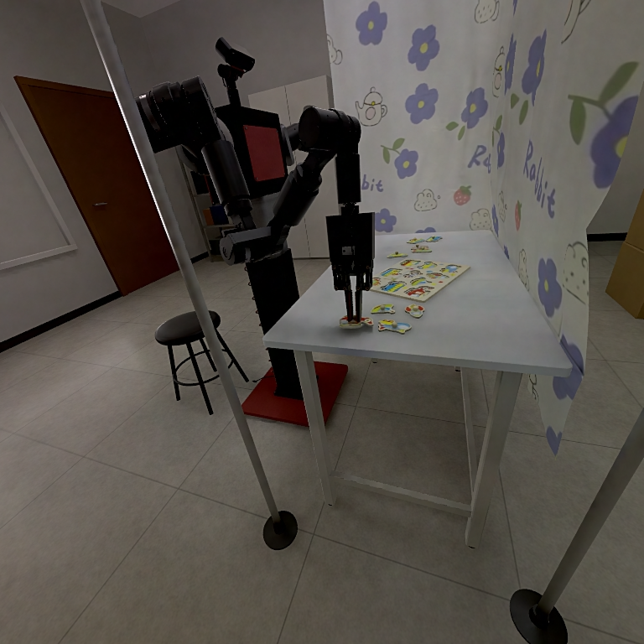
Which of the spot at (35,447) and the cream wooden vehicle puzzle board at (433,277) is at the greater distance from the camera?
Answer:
The spot at (35,447).
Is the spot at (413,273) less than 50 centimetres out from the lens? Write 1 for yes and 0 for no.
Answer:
0
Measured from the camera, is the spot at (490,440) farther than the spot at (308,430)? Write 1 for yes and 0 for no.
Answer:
0
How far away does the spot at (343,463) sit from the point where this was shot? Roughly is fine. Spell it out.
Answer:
One hundred twenty centimetres.
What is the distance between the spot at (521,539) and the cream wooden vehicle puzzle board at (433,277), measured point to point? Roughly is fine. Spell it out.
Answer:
Eighty-five centimetres.
